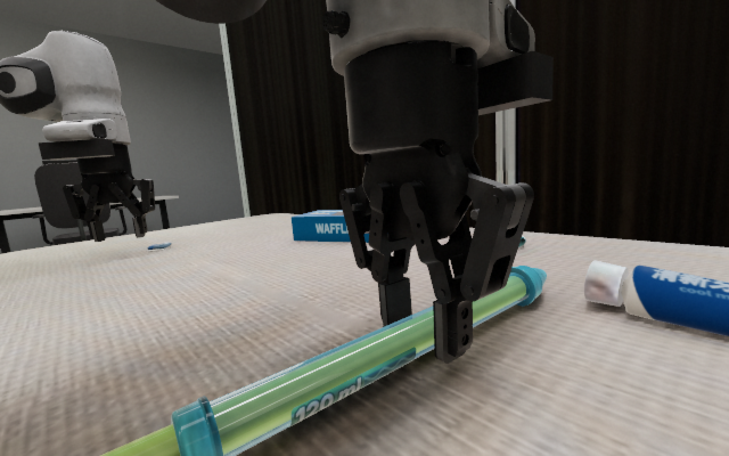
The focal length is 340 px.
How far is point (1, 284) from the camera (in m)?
0.495
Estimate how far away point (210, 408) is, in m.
0.140
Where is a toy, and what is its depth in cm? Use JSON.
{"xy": [367, 353], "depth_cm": 18.4}
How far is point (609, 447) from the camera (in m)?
0.143
